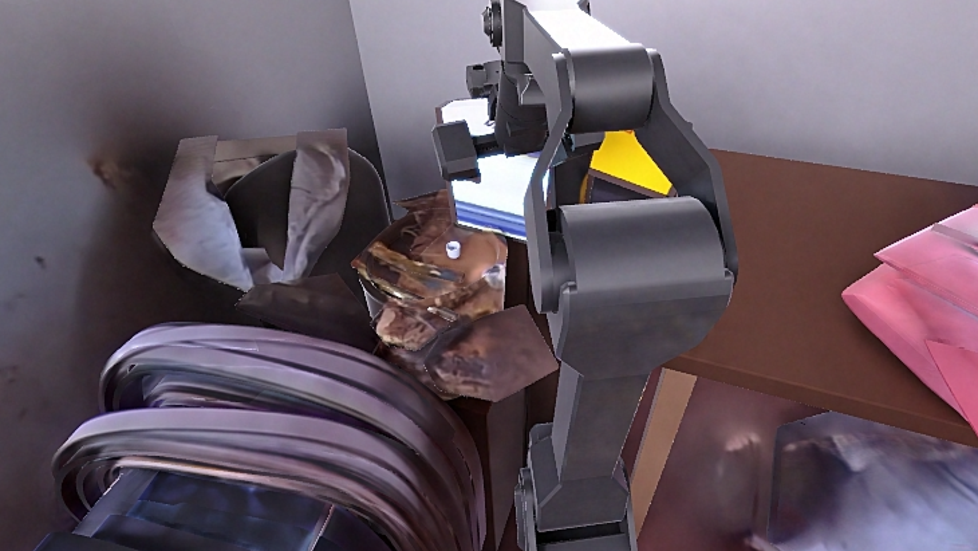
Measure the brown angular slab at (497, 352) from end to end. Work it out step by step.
Real span ~ 16.2 cm
Edge pixels: (435, 386), (538, 330)
Span in the image = sqrt((538 - 435)**2 + (386 - 330)**2) = 117 px
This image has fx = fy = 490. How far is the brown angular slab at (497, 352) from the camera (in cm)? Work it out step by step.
Depth = focal length * real span / span in the image = 490 * 16.2 / 117 = 67.8 cm
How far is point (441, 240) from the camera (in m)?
0.801
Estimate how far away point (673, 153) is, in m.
0.228
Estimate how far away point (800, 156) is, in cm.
175.7
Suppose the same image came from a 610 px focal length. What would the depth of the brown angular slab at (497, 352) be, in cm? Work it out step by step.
Depth = focal length * real span / span in the image = 610 * 16.2 / 117 = 84.5 cm
